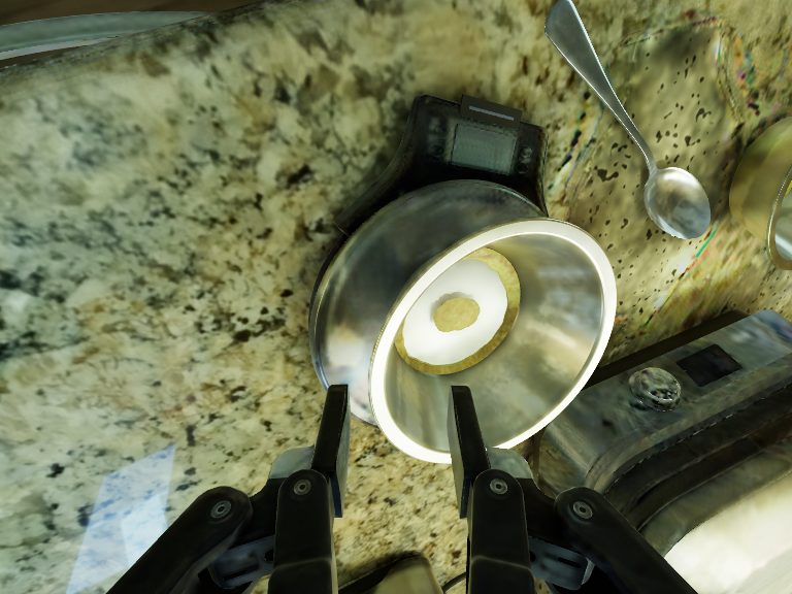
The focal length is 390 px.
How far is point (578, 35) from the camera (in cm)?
21.9
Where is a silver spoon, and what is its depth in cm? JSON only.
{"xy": [664, 199], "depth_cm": 29.7}
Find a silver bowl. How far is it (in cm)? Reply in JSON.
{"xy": [515, 359], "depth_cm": 24.7}
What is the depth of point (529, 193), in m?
0.236
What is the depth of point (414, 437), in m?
0.199
